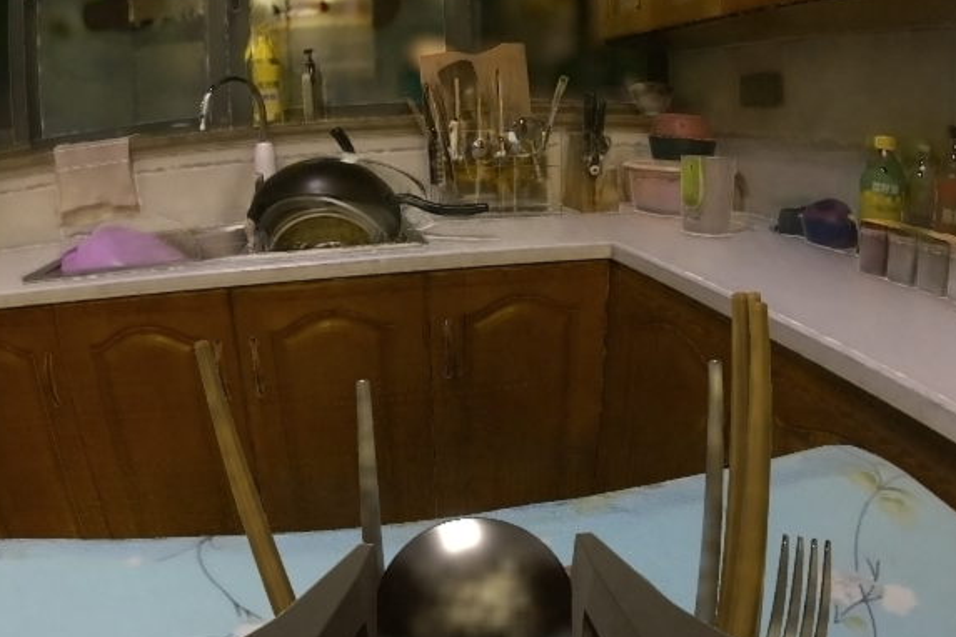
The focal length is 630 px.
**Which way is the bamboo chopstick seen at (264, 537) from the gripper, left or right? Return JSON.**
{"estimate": "left"}

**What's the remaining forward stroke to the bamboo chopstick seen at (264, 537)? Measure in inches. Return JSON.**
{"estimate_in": 1.1}

